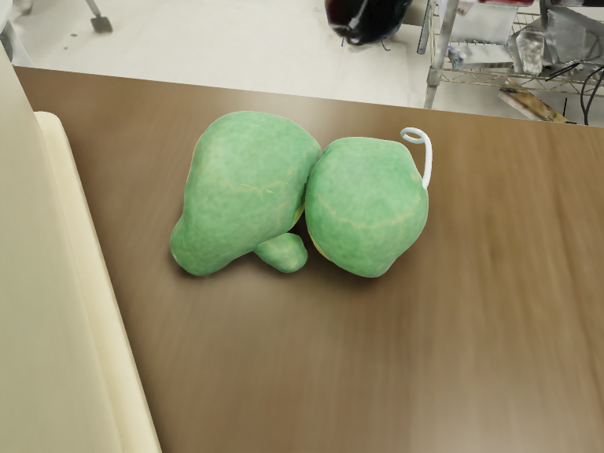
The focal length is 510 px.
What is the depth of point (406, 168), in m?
0.127
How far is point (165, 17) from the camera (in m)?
1.602
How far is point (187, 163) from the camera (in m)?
0.167
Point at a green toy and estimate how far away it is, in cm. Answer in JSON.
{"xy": [376, 222], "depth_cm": 11.9}
